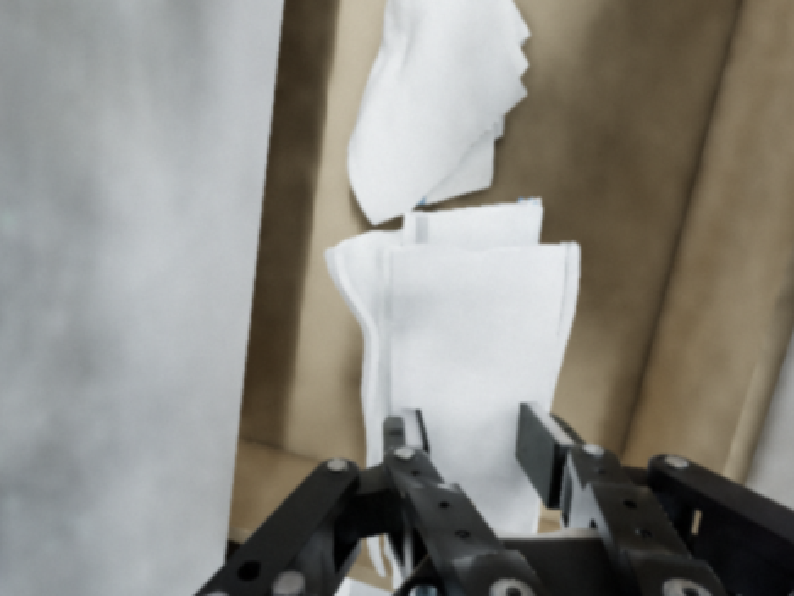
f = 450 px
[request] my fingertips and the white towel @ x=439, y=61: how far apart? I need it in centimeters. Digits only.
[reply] 23.2
